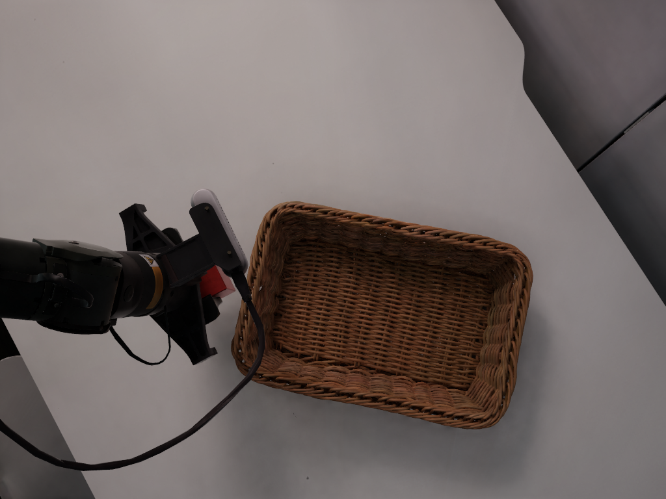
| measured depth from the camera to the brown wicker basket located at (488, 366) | 31.4 inches |
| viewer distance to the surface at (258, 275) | 30.9 inches |
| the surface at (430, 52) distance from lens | 34.5 inches |
